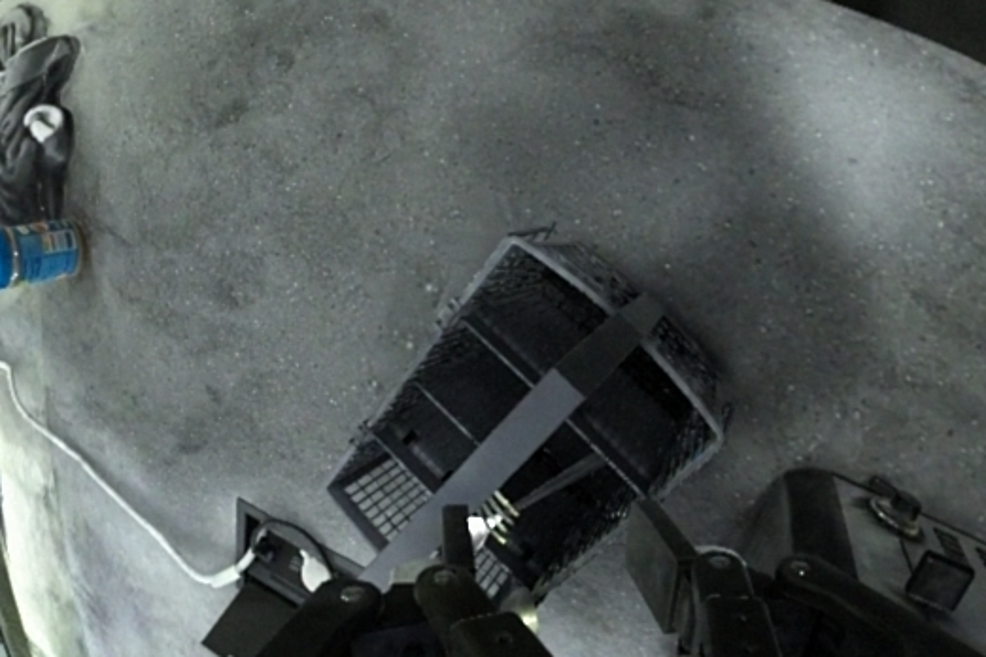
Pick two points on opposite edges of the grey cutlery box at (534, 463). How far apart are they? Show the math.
True size ≈ 15.2 cm
Endpoints: (413, 358), (618, 536)
Size in the image = √((618 - 413)² + (536 - 358)²) = 271 px
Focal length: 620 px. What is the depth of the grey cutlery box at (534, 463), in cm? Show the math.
Distance from the camera = focal length · true size / size in the image = 620 · 15.2 / 271 = 34.8 cm
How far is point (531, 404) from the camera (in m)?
0.224
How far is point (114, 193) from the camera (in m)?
0.608
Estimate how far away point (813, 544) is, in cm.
28.0
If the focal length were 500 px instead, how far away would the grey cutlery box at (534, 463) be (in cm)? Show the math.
Distance from the camera = focal length · true size / size in the image = 500 · 15.2 / 271 = 28.0 cm
